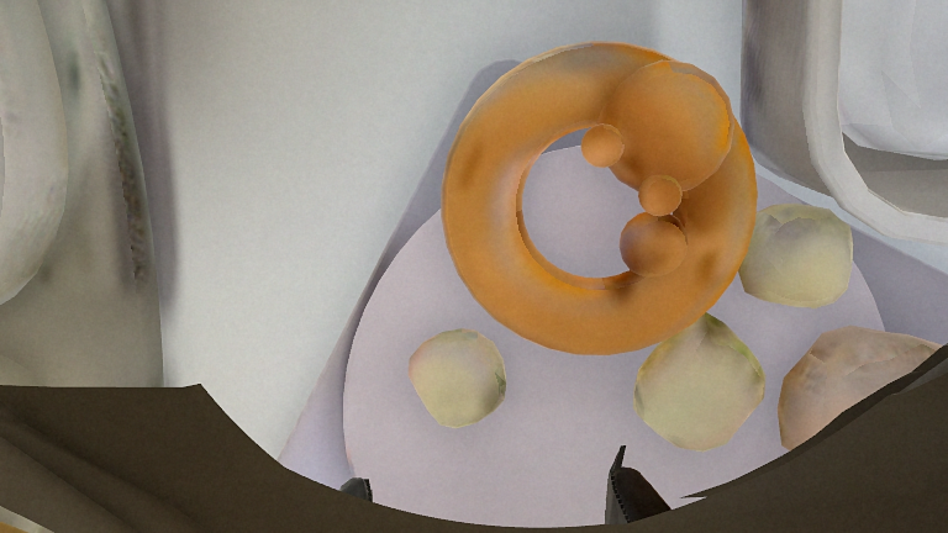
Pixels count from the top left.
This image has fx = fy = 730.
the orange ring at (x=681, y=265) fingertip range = 6.3 cm
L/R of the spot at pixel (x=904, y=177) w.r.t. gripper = Right
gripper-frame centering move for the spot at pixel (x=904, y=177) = 9.6 cm right and 1.7 cm up
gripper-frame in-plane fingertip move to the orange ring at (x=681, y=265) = 3.8 cm right and 1.2 cm up
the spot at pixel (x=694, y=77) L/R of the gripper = Right
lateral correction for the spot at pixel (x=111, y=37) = Left
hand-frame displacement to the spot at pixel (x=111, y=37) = 8.9 cm left, 4.3 cm up and 10.2 cm forward
